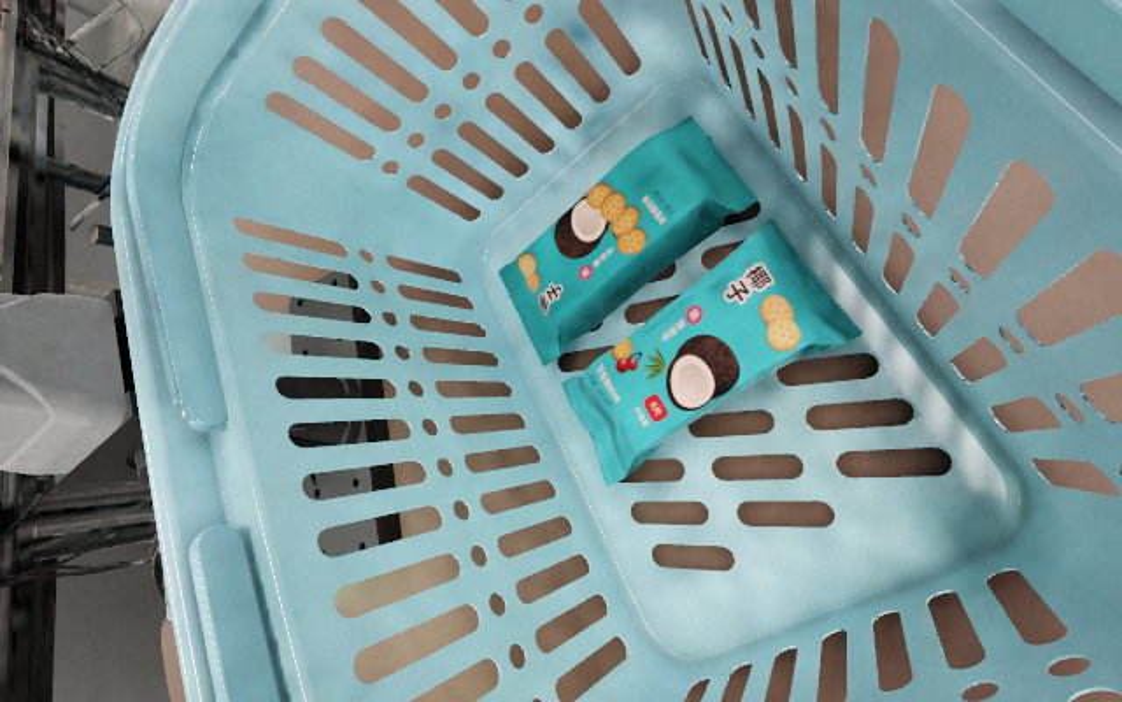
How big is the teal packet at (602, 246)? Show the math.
Actual size ≈ 12.4 cm
Endpoints: (519, 313), (722, 153)
Size in pixels = √((722 − 519)² + (313 − 153)²) = 258 px
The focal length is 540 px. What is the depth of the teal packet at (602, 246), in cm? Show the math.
Distance from the camera = focal length × actual size ÷ size in pixels = 540 × 12.4 ÷ 258 = 26.0 cm
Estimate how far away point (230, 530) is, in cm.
15.5
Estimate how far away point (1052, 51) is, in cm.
7.3
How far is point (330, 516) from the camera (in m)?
0.176
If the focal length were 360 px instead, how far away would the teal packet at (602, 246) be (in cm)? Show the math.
Distance from the camera = focal length × actual size ÷ size in pixels = 360 × 12.4 ÷ 258 = 17.3 cm
